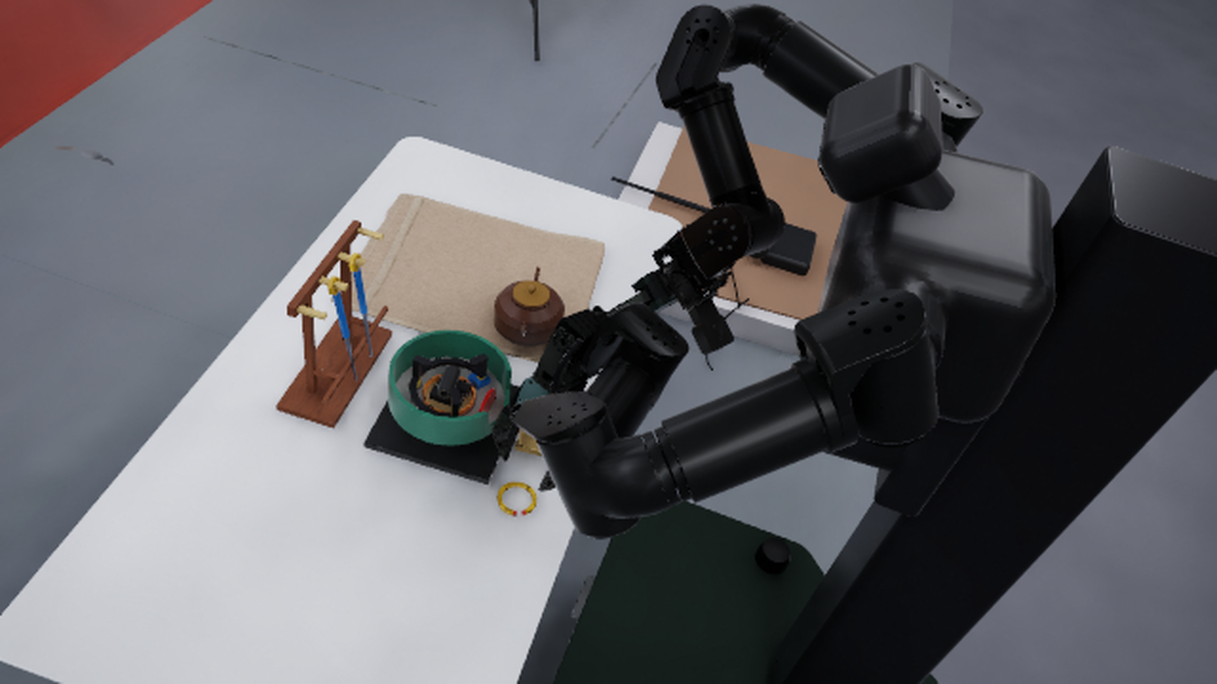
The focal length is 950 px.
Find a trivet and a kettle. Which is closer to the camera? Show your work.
Trivet: at (421, 365), depth ~ 138.2 cm
Kettle: at (527, 310), depth ~ 152.7 cm
Depths: 138.2 < 152.7
Closer to the camera: trivet
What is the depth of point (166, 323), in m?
2.506
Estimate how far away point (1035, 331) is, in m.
0.957
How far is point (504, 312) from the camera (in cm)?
153.2
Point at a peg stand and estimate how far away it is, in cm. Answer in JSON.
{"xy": [328, 386], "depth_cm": 142.8}
